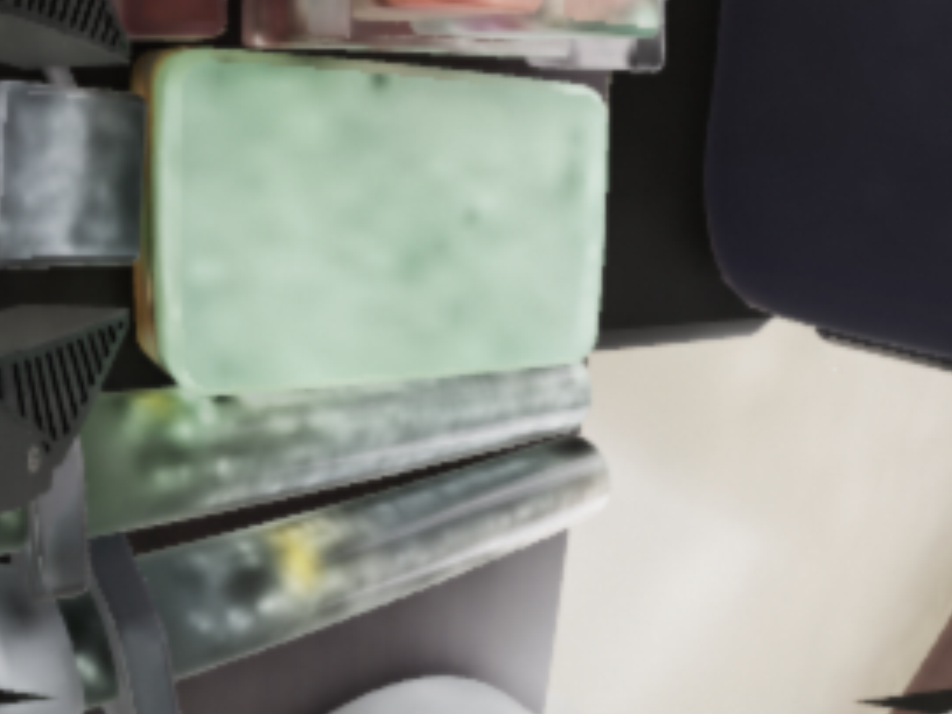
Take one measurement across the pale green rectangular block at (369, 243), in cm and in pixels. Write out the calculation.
True size ~ 8.5 cm
Opposite edges: (369, 60), (369, 384)
Apparent size = 384 - 60 = 324 px
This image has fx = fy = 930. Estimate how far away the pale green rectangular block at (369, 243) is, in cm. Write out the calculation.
Depth = focal length * true size / apparent size = 930 * 8.5 / 324 = 24.4 cm
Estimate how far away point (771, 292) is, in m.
0.654
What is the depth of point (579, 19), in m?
0.218
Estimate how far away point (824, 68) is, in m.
0.578
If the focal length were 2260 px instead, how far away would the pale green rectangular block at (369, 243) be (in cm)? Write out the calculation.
Depth = focal length * true size / apparent size = 2260 * 8.5 / 324 = 59.3 cm
